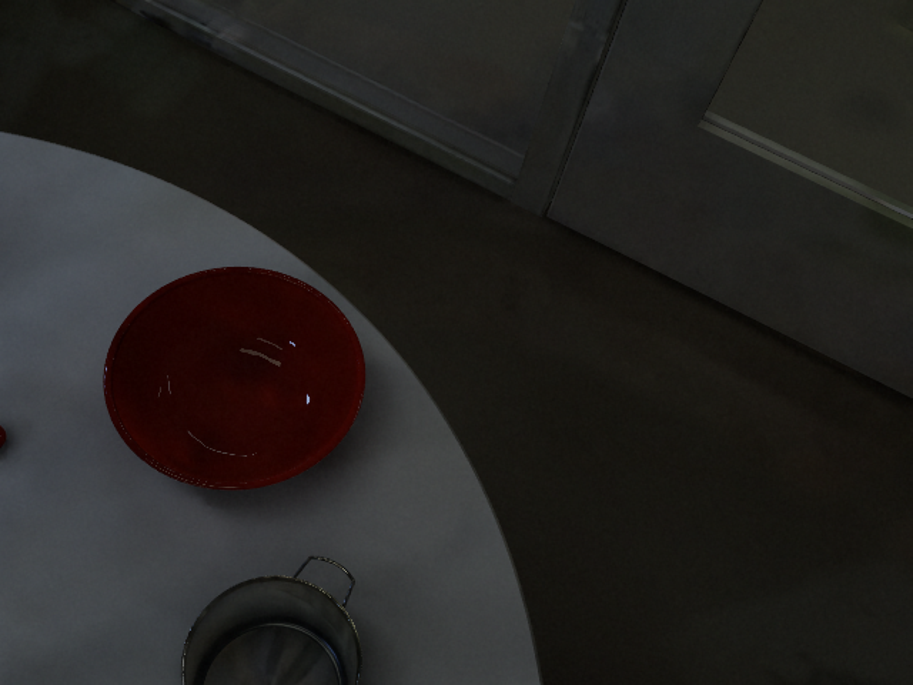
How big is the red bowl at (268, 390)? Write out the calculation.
Actual size ≈ 16.1 cm
Opposite edges: (102, 378), (364, 378)
Size in the image = 364 - 102 = 262 px
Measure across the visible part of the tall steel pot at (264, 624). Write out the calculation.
Actual size ≈ 8.4 cm
Opposite edges: (195, 620), (352, 620)
Size in the image = 352 - 195 = 157 px
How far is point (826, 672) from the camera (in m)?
1.44
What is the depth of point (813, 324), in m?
1.70
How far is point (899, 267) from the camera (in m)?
1.54
